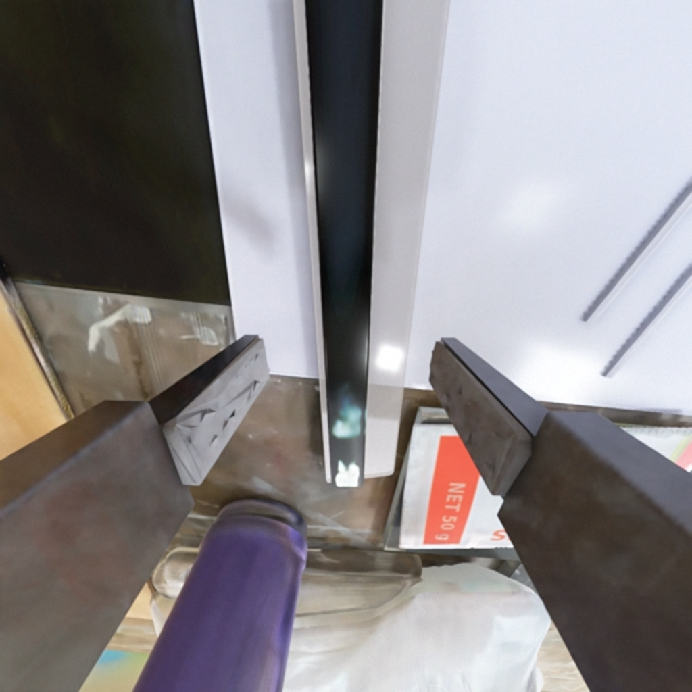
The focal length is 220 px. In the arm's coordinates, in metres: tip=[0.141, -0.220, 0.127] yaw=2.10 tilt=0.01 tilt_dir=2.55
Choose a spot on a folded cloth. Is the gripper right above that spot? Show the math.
Folded cloth: at (355, 586)
Where the gripper would land: (349, 316)
Offset right in the picture: about 0.009 m
Offset up in the picture: about -0.270 m
Picture right, in the arm's axes = (cos(yaw), sin(yaw)) = (cos(2.10), sin(2.10)) = (-0.505, 0.863)
Picture up, in the arm's axes = (-sin(yaw), cos(yaw)) = (-0.863, -0.505)
Move = offset right * picture right + offset up * picture up = 0.009 * (-0.505, 0.863) + (-0.270) * (-0.863, -0.505) = (0.228, 0.144) m
Target = tip + move = (0.141, -0.220) + (0.228, 0.144) = (0.369, -0.076) m
Length of the move = sqrt(0.228^2 + 0.144^2) = 0.270 m
Lined up (within 0.02 m)? 0.270 >= 0.02, so no
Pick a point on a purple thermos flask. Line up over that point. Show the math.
Purple thermos flask: at (240, 578)
Where the gripper would land: (349, 316)
Offset right in the picture: about -0.078 m
Offset up in the picture: about -0.189 m
Picture right, in the arm's axes = (cos(yaw), sin(yaw)) = (cos(2.10), sin(2.10)) = (-0.505, 0.863)
Picture up, in the arm's axes = (-sin(yaw), cos(yaw)) = (-0.863, -0.505)
Move = offset right * picture right + offset up * picture up = -0.078 * (-0.505, 0.863) + (-0.189) * (-0.863, -0.505) = (0.202, 0.028) m
Target = tip + move = (0.141, -0.220) + (0.202, 0.028) = (0.343, -0.192) m
Length of the move = sqrt(0.202^2 + 0.028^2) = 0.204 m
Lined up to begin with (within 0.02 m)? 0.204 >= 0.02, so no
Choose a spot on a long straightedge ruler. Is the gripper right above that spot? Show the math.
Long straightedge ruler: at (363, 176)
Where the gripper would land: (349, 316)
Offset right in the picture: about 0.005 m
Offset up in the picture: about 0.061 m
Picture right, in the arm's axes = (cos(yaw), sin(yaw)) = (cos(2.10), sin(2.10)) = (-0.505, 0.863)
Picture up, in the arm's axes = (-sin(yaw), cos(yaw)) = (-0.863, -0.505)
Move = offset right * picture right + offset up * picture up = 0.005 * (-0.505, 0.863) + 0.061 * (-0.863, -0.505) = (-0.055, -0.026) m
Target = tip + move = (0.141, -0.220) + (-0.055, -0.026) = (0.086, -0.246) m
Length of the move = sqrt((-0.055)^2 + (-0.026)^2) = 0.061 m
Lined up (within 0.02 m)? 0.061 >= 0.02, so no
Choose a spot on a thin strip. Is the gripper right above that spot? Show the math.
Thin strip: at (684, 284)
Where the gripper would land: (349, 316)
Offset right in the picture: about 0.177 m
Offset up in the picture: about 0.016 m
Picture right, in the arm's axes = (cos(yaw), sin(yaw)) = (cos(2.10), sin(2.10)) = (-0.505, 0.863)
Picture up, in the arm's axes = (-sin(yaw), cos(yaw)) = (-0.863, -0.505)
Move = offset right * picture right + offset up * picture up = 0.177 * (-0.505, 0.863) + 0.016 * (-0.863, -0.505) = (-0.103, 0.145) m
Target = tip + move = (0.141, -0.220) + (-0.103, 0.145) = (0.038, -0.075) m
Length of the move = sqrt((-0.103)^2 + 0.145^2) = 0.178 m
Lined up (within 0.02 m)? 0.178 >= 0.02, so no
